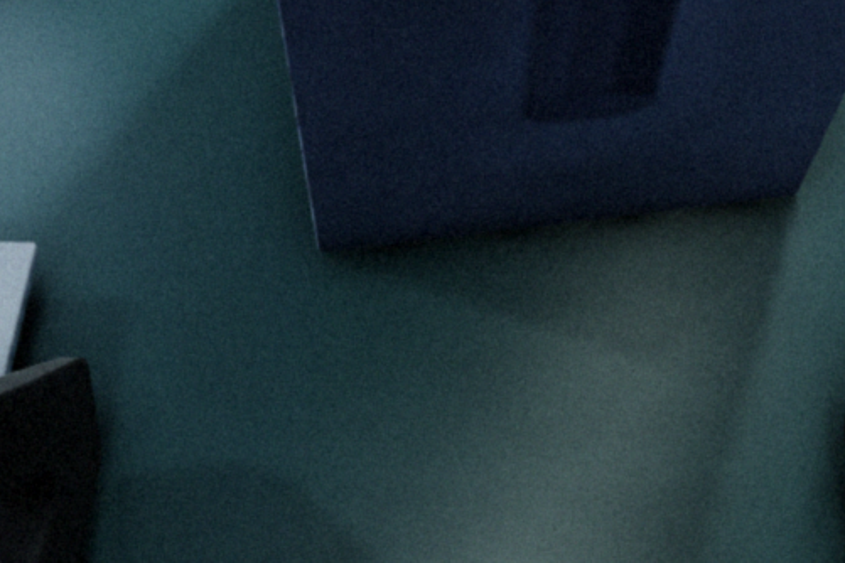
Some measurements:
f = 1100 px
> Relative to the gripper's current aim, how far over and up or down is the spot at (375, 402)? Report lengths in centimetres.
The lateral and vertical move bringing the gripper in line with the spot at (375, 402) is 1.2 cm to the left and 0.6 cm down.
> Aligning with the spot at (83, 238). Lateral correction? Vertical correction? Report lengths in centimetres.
Lining the jaws up with the spot at (83, 238) requires a translation of 5.2 cm to the left and 0.7 cm up.
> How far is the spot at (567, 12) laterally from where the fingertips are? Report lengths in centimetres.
The lateral shift required before the jaws line up with the spot at (567, 12) is 1.0 cm to the right.
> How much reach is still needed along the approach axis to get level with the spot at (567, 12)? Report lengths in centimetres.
The forward offset of the spot at (567, 12) from the gripper's fingertips along the gripper's axis is 0.7 cm.
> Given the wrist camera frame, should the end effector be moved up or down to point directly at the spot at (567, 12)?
To line up on the spot at (567, 12), the camera view shows the gripper should go up.
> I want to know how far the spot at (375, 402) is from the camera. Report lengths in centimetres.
Seen from the camera, the spot at (375, 402) lies at a depth of 13.7 cm.
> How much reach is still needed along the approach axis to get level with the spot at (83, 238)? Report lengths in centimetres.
The axial distance from the jaws to the spot at (83, 238) is 2.8 cm.
